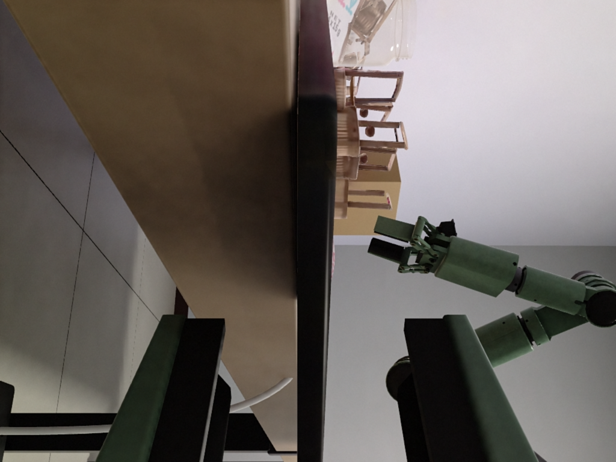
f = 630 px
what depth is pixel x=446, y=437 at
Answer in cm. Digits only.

9.7

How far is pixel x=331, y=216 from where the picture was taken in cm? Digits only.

9.3

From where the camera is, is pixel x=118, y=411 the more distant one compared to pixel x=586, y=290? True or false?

False.

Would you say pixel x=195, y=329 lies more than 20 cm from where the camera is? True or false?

False.

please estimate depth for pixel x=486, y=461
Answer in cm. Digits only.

9.3

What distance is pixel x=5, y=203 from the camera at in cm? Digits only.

157.9

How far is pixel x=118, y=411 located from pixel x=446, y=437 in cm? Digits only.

5.2

